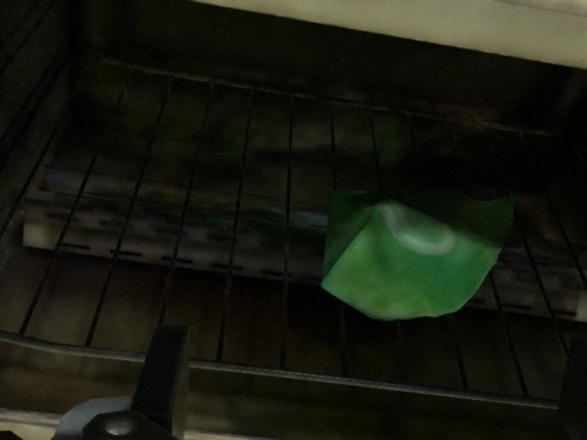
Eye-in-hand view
[INFO] the oven rack at (305, 375) vertical displacement from fingertip boresight, wrist camera: down 3 cm
[INFO] pixel (201, 107) left-right offset from the jaws: left 5 cm
[INFO] the oven rack at (305, 375) L/R of the gripper: left
[INFO] pixel (205, 41) vertical alignment error from the gripper axis, hand camera: up 6 cm
[INFO] pixel (205, 41) left-right relation to gripper: left
